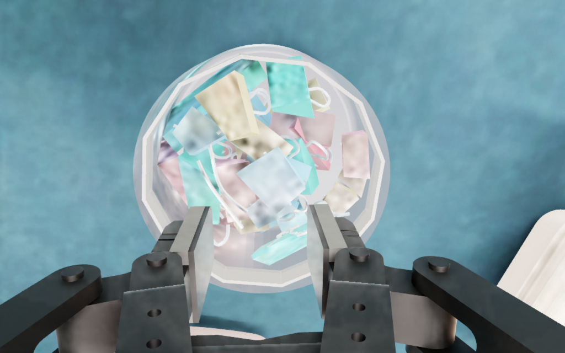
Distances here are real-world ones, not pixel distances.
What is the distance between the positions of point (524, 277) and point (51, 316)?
0.743 feet

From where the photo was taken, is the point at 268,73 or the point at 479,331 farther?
the point at 268,73

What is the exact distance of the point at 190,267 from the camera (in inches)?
4.80

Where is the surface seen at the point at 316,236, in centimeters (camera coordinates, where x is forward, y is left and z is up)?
(13.6, -1.0, -1.8)

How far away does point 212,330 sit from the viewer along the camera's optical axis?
0.264 metres

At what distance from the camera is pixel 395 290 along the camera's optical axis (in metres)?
0.109

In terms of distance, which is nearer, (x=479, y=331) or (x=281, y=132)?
(x=479, y=331)

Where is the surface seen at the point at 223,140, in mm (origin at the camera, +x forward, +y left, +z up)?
(206, 27, 16)

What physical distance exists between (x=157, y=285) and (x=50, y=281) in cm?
2.5

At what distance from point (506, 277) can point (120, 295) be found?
222mm

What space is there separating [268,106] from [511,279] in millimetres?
167

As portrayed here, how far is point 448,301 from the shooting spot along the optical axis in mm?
99

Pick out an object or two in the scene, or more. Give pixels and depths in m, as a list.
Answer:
- light blue square (288, 185): 0.186 m

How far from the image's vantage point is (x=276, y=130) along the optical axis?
0.655 ft

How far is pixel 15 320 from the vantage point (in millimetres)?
90

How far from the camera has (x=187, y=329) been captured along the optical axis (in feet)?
0.260

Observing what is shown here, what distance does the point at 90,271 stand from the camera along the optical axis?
4.28 inches

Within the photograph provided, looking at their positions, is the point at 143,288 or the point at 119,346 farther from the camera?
the point at 143,288
